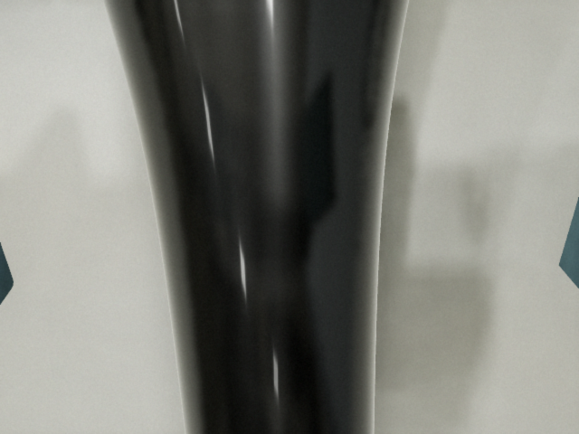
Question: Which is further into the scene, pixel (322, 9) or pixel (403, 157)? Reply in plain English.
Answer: Of pixel (322, 9) and pixel (403, 157), the one sitting further away is pixel (403, 157).

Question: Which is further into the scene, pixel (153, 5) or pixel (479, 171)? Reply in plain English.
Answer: Of pixel (153, 5) and pixel (479, 171), the one sitting further away is pixel (479, 171).

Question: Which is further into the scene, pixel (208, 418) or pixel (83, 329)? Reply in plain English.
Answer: Of pixel (208, 418) and pixel (83, 329), the one sitting further away is pixel (83, 329).

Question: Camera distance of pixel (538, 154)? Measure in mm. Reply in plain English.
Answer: The estimated depth of pixel (538, 154) from the camera is 151 millimeters.

